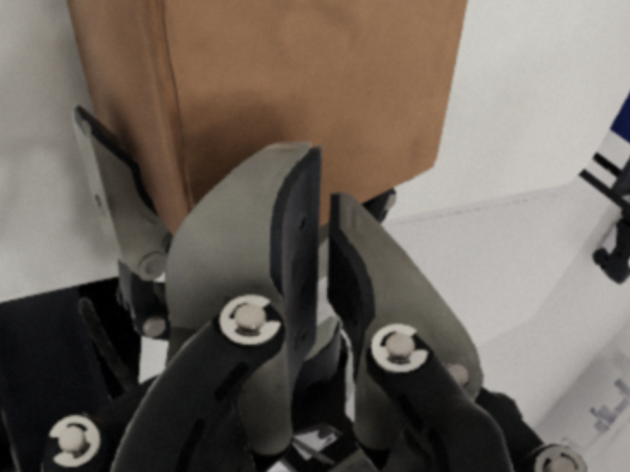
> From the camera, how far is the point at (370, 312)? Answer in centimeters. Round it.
Approximately 10 cm.
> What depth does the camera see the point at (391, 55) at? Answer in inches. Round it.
Roughly 5 in from the viewpoint.
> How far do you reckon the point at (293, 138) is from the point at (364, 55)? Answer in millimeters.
About 24 mm, straight-line.
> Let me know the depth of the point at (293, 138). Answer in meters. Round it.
Around 0.12 m.
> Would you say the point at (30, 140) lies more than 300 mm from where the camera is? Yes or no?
no
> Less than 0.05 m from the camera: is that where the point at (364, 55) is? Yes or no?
no
